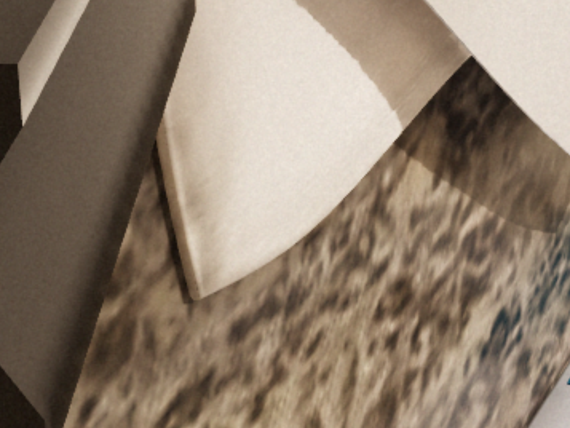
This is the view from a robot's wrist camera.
whats closer to the camera point [249, 281] or point [443, 248] Point [249, 281], I think.
From the camera's point of view, is point [345, 408] or point [170, 245] farther away? Probably point [345, 408].
Of point [117, 95] and point [510, 427], which lies nearer to the camera? That would be point [117, 95].
Compute the depth of point [470, 261] in camera coordinates. Answer in m. I'd estimate 0.323 metres.
So how far is point [170, 245] from point [470, 261] (m)? Estimated: 0.117 metres.
Straight-line distance, point [249, 281] to point [345, 408] (m)? Somewhere around 0.052 metres.
